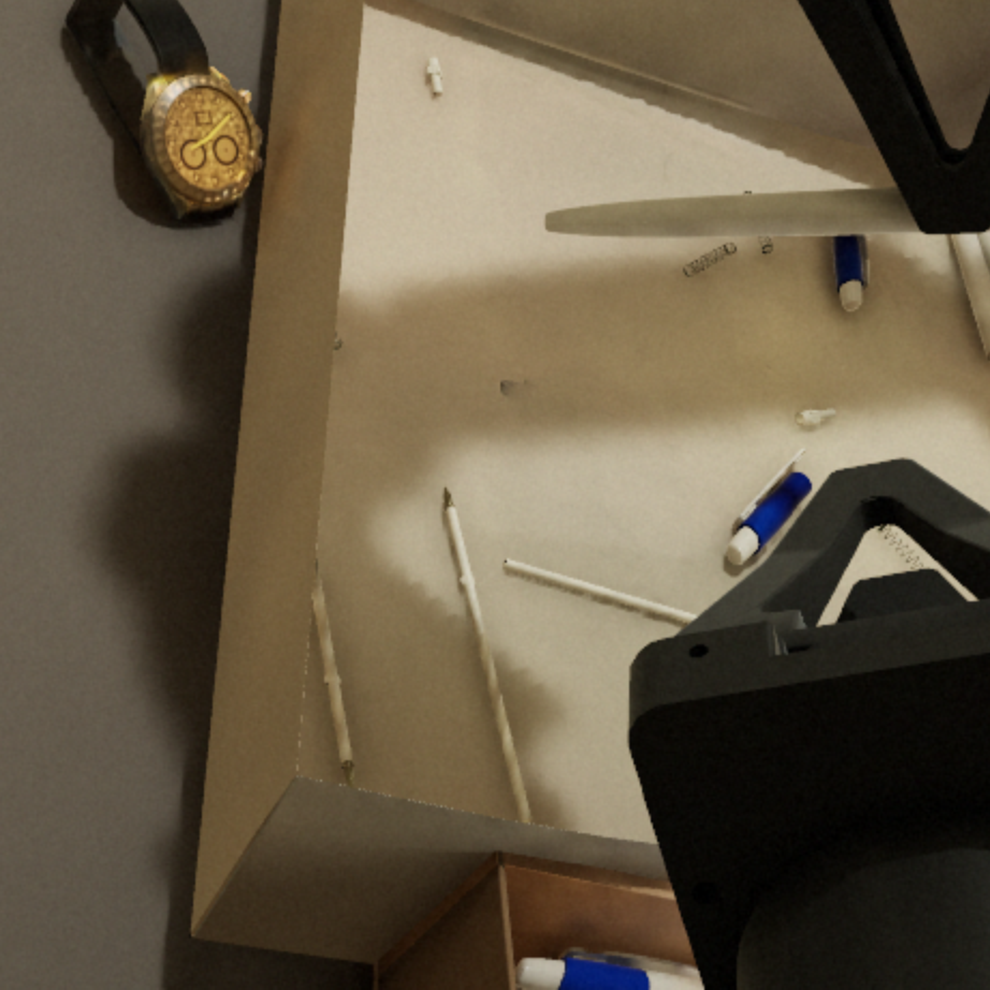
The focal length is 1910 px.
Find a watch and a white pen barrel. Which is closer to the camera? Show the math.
Watch: pixel (217, 162), depth ≈ 59.9 cm
White pen barrel: pixel (617, 215), depth ≈ 43.7 cm
Compare the depths: 43.7 < 59.9
Closer to the camera: white pen barrel
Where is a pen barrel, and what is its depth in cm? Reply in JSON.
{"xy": [967, 256], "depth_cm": 75.7}
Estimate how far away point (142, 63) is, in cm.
63.9
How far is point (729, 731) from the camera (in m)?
0.229
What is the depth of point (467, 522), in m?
0.570
